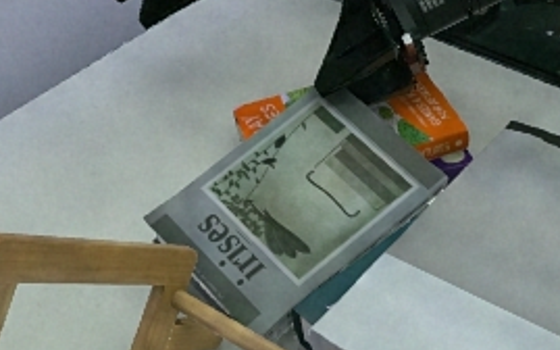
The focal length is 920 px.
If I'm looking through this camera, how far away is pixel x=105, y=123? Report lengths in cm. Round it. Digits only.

104

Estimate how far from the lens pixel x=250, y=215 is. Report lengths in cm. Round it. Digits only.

79

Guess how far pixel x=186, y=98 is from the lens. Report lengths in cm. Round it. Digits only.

105

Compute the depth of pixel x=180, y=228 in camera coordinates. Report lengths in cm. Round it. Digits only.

78

